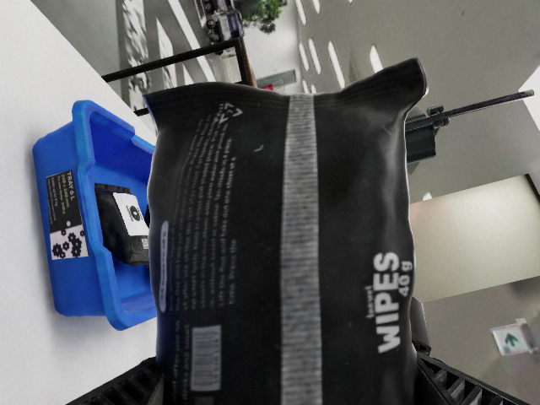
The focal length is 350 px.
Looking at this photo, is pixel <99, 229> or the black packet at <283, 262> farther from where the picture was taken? pixel <99, 229>
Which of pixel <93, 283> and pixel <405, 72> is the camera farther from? pixel <93, 283>
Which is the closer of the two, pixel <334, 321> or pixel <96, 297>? pixel <334, 321>
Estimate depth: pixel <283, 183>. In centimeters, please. about 8.5 cm
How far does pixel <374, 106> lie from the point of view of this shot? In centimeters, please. about 9.8 cm
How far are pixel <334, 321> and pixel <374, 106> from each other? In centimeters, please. about 6.0 cm
